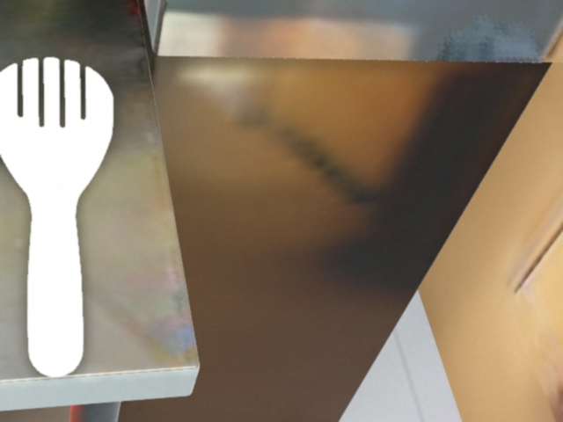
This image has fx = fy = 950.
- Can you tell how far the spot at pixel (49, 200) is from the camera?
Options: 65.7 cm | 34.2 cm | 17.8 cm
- 65.7 cm
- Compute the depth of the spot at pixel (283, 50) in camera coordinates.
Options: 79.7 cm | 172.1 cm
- 79.7 cm
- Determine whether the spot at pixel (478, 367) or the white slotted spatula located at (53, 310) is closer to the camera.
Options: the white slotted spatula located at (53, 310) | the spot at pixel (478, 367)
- the white slotted spatula located at (53, 310)
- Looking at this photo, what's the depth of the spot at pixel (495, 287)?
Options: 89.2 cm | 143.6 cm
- 143.6 cm
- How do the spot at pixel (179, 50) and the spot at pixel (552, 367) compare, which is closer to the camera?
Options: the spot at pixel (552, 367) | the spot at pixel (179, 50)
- the spot at pixel (179, 50)
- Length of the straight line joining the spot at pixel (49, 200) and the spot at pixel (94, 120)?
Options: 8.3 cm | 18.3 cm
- 8.3 cm
